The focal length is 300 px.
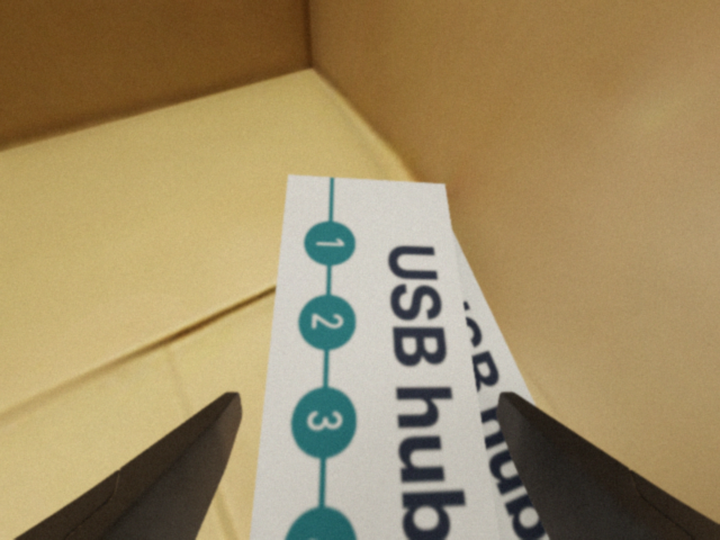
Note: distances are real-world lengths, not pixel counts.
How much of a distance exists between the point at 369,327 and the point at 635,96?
9.4cm

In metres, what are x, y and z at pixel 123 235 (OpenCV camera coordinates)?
(-0.131, -0.019, 0.164)

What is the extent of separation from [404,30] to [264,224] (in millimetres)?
118

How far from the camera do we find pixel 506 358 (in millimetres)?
121

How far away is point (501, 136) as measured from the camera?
4.30 inches

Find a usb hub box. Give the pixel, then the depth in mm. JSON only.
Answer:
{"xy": [368, 421], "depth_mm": 91}

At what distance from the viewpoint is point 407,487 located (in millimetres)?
85

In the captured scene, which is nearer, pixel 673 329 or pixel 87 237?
pixel 673 329

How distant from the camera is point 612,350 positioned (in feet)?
0.360

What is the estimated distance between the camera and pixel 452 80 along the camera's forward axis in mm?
118

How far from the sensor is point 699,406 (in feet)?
0.309

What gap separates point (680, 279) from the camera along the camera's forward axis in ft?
0.266

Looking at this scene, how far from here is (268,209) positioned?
180mm

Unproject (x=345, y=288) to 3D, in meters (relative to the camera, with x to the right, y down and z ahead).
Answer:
(-0.005, 0.007, 0.107)

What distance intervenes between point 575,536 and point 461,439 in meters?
0.031

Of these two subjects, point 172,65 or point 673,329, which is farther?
point 172,65

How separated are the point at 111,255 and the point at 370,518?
17.4 cm

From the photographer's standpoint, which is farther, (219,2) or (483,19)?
(219,2)
